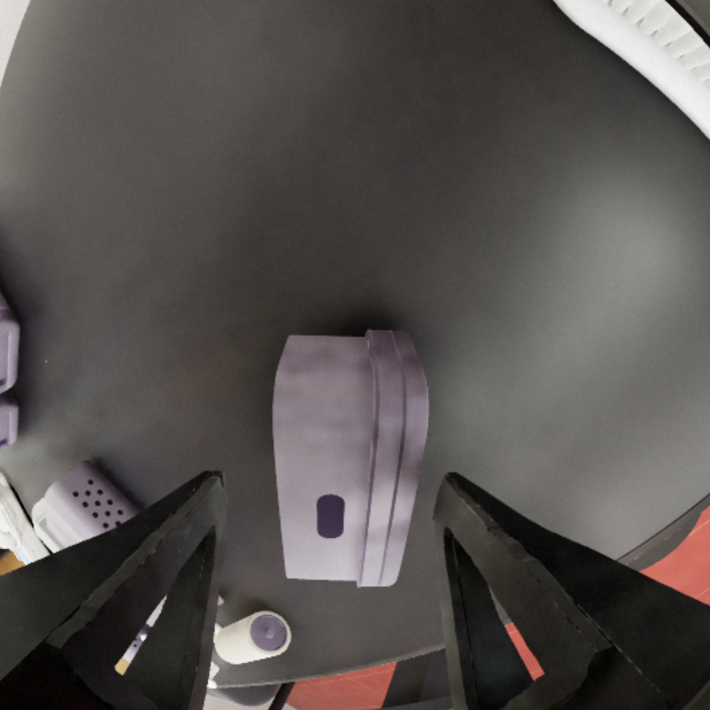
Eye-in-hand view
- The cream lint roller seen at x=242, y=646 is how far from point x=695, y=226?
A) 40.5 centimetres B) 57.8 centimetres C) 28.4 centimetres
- C
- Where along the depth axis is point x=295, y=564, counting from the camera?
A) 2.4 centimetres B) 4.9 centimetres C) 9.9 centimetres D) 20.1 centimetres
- C
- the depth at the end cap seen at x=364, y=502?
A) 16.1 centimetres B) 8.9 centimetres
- B
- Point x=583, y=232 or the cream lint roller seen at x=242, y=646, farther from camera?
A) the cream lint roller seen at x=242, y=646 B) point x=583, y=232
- A
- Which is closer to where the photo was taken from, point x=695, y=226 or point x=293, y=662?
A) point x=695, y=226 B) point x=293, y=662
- A
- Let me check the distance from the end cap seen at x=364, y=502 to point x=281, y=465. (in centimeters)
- 2.2 centimetres
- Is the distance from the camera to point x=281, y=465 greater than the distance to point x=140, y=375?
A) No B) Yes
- A
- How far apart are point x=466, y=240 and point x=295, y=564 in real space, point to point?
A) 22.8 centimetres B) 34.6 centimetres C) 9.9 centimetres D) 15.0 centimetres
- C
